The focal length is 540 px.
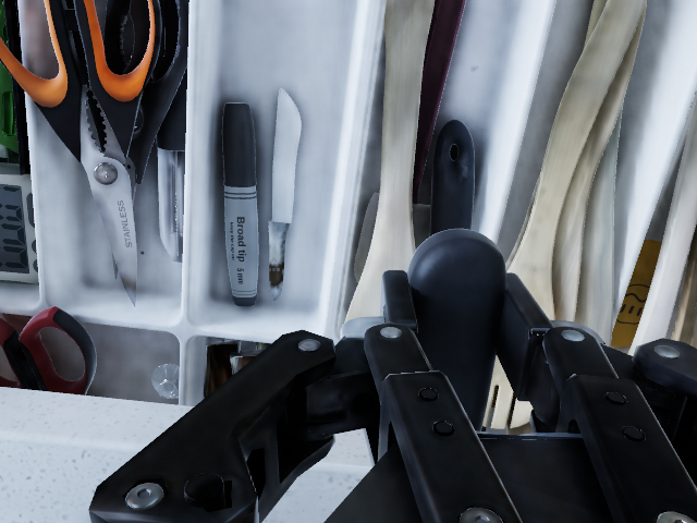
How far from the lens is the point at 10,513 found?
27.6 centimetres

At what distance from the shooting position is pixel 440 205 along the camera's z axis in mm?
348

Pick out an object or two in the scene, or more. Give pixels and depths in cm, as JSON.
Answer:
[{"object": "orange handled scissors", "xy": [113, 100], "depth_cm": 30.6}, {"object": "wooden utensil", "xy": [529, 259], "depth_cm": 34.2}, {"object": "black handled utensil", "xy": [445, 203], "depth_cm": 34.7}, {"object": "marker", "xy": [237, 214], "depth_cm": 36.2}]

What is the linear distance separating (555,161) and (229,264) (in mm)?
225

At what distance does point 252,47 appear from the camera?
33.7 cm

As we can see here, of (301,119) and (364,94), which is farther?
(301,119)

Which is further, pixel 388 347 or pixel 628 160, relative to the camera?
pixel 628 160

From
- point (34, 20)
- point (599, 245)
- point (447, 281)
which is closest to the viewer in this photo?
point (447, 281)

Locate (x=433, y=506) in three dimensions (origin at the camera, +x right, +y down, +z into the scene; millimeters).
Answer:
(11, 33, 72)

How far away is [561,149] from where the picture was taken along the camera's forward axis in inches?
12.95

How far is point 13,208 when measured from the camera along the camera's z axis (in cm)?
35.5

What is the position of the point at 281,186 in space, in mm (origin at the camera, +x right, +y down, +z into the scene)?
(-45, -50, 362)

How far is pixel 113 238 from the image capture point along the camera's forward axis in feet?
1.13

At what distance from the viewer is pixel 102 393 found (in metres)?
0.42

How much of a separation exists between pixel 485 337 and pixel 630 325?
0.29 meters

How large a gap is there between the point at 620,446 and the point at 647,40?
335 millimetres

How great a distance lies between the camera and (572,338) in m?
0.12

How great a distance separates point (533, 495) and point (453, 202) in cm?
27.8
